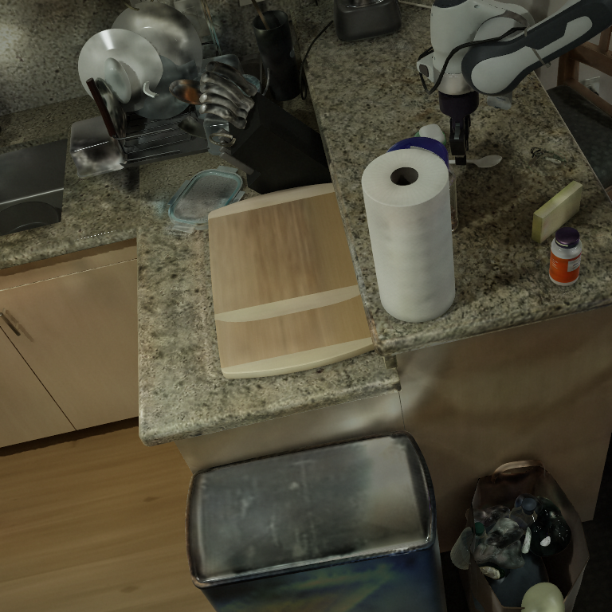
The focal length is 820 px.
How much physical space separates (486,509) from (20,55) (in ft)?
5.504

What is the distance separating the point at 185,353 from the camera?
1.632 m

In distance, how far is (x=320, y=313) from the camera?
5.271 ft

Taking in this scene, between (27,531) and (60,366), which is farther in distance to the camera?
(27,531)

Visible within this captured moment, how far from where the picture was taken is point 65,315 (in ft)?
6.983

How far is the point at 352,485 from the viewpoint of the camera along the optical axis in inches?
62.71

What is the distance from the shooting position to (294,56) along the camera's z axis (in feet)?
6.744

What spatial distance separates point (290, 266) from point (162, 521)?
1.046m

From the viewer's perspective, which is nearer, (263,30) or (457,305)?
(457,305)

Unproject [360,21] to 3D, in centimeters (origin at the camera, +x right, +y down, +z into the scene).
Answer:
(13.4, -70.0, 200.4)

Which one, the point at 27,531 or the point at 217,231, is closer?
the point at 217,231

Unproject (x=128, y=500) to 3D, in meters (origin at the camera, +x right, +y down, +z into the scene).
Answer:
(-0.529, 0.582, 2.435)

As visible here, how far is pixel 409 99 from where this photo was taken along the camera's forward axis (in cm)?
185.7

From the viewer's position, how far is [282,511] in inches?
62.31

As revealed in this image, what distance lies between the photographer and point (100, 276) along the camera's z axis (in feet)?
6.704

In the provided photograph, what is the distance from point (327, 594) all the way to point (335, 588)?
0.028 metres

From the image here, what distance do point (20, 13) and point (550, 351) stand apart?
156.9cm
